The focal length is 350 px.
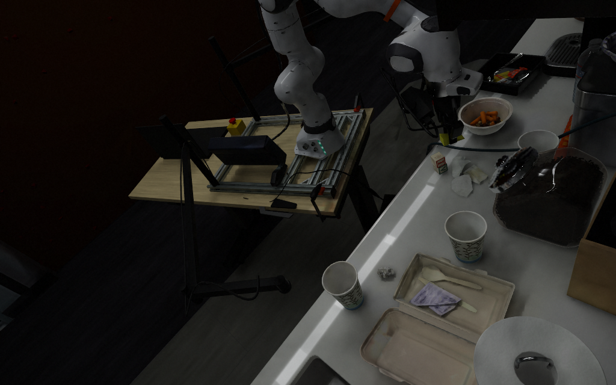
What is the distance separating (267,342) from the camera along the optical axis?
1873 millimetres

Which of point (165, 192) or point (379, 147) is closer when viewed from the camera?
point (165, 192)

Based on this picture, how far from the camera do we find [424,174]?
1.11 m

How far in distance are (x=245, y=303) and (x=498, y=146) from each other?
1.60m

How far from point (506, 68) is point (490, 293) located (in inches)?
35.65

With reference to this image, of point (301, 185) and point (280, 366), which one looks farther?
point (301, 185)

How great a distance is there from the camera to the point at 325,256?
2107mm

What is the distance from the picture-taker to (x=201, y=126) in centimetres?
212.7

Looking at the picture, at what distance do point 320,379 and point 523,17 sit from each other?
2.929 feet

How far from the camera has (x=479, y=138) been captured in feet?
3.69

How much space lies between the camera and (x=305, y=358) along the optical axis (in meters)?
0.86

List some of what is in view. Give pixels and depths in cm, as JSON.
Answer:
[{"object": "blue cable", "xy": [513, 150], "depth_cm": 99.6}, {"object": "beige food container", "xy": [394, 351], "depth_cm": 77.6}, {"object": "paper cup", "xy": [347, 287], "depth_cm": 92.8}, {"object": "white bowl", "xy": [495, 105], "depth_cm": 114.7}]

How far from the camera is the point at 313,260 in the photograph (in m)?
2.12

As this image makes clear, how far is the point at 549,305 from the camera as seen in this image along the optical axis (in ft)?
2.44

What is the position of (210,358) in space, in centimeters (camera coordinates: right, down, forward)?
(-53.4, 90.5, 193.7)

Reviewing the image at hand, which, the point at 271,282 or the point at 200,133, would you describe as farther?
the point at 200,133

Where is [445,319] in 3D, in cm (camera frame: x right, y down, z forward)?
(30.3, 28.0, 78.1)

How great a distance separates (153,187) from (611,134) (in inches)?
72.40
